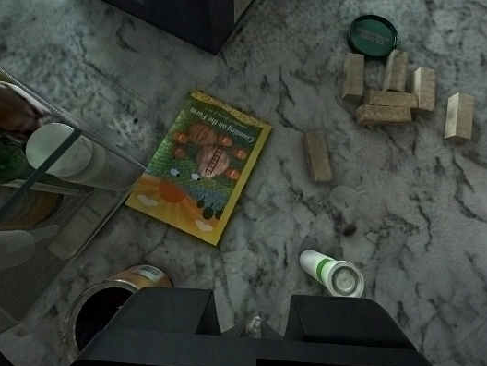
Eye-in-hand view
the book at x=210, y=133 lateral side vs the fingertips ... left
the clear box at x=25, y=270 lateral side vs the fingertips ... left
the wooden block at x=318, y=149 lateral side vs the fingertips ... right
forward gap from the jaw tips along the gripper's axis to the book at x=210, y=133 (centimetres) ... 16.4
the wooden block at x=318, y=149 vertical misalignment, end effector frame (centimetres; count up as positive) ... 12.1
